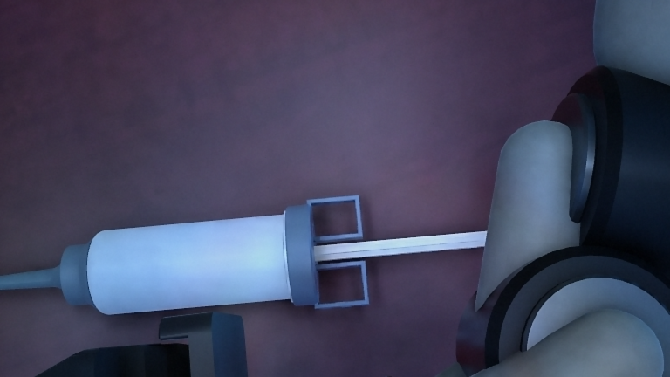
The Euclidean distance from the point at (x=63, y=8) to the white syringe barrel near (x=204, y=268) measures 191 millimeters.
The Euclidean distance from the gray ring coupler near (x=68, y=274) to the point at (x=615, y=312) measures 270 millimeters.
The Euclidean distance from the point at (x=526, y=275) to the point at (x=622, y=95) measures 55 millimeters.
The Euclidean distance from the point at (x=99, y=98) to the point at (x=238, y=165) measures 91 millimeters.
Depth comparison of the point at (x=622, y=95) and the gray ring coupler near (x=68, y=274): the farther is the gray ring coupler near (x=68, y=274).
The camera is separated from the white syringe barrel near (x=204, y=268) by 343 millimeters.
The point at (x=615, y=312) is at a depth of 171 millimeters.
